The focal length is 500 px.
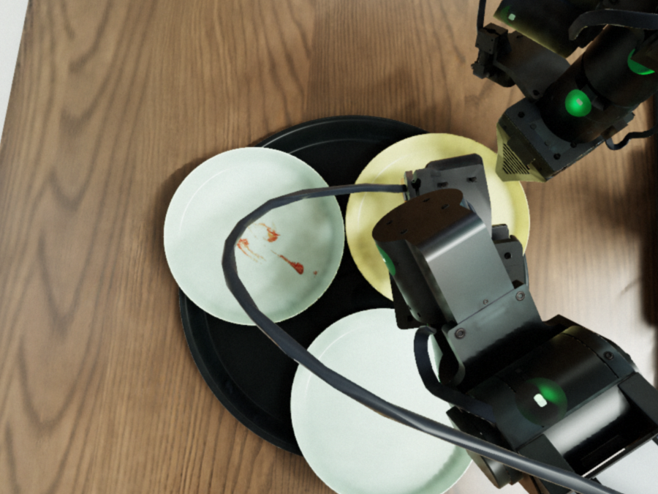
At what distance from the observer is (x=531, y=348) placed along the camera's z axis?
277 mm

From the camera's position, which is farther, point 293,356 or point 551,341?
point 551,341

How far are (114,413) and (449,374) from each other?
38.3 cm

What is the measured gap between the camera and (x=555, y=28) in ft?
1.087

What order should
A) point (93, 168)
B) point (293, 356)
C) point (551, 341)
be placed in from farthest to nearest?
1. point (93, 168)
2. point (551, 341)
3. point (293, 356)

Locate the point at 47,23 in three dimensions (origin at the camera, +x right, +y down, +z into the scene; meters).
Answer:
(-0.339, -0.269, 0.604)

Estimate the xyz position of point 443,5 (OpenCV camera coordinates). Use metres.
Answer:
(0.135, -0.285, 0.599)

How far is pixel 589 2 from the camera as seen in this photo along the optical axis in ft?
1.023

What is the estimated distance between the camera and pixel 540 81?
0.416m

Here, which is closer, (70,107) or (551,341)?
(551,341)

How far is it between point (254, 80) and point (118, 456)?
43.6 centimetres

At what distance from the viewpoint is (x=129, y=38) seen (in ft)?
1.964

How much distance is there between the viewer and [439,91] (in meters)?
0.580

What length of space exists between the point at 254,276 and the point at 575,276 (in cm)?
34.3

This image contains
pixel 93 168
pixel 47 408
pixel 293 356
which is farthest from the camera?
pixel 93 168

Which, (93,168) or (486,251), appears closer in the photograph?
(486,251)

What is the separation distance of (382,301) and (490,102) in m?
0.259

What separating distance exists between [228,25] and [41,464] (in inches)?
20.75

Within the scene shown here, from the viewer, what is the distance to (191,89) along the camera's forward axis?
586 millimetres

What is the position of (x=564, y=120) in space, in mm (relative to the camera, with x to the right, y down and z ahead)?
(183, -98, 393)

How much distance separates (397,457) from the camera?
484mm

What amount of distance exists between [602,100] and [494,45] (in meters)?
0.096

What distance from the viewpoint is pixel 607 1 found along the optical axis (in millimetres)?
299
